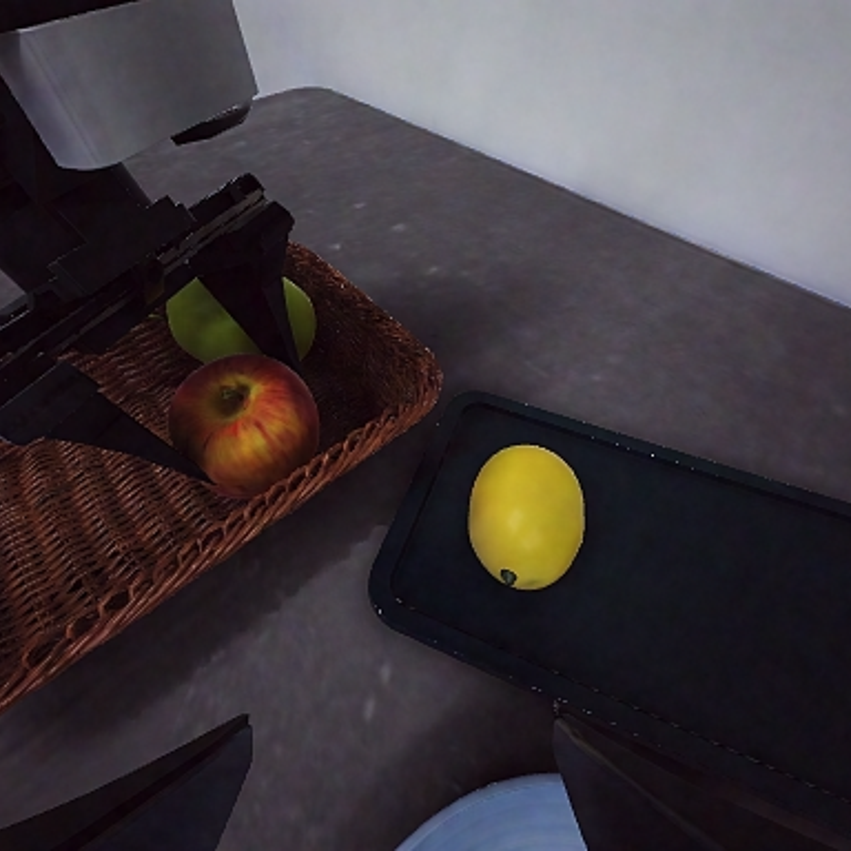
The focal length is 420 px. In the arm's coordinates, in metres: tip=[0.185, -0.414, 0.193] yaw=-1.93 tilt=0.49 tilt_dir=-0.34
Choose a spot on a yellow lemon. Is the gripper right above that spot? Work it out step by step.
Yellow lemon: at (546, 501)
Going straight down, the gripper lands at: (408, 733)
Gap right in the image ~ 0.061 m
Gap up in the image ~ 0.084 m
Image right, in the arm's axes = (cos(yaw), sin(yaw)) = (cos(-1.93), sin(-1.93)) = (-0.352, -0.936)
Image up, in the arm's axes = (-sin(yaw), cos(yaw)) = (0.936, -0.352)
Move = gap right * image right + gap up * image up = 0.061 * (-0.352, -0.936) + 0.084 * (0.936, -0.352) = (0.057, -0.087) m
Goal = tip + move = (0.185, -0.414) + (0.057, -0.087) = (0.242, -0.501) m
Distance to move = sqrt(0.057**2 + (-0.087)**2) = 0.104 m
Lined up (within 0.02 m)? 0.104 >= 0.02, so no
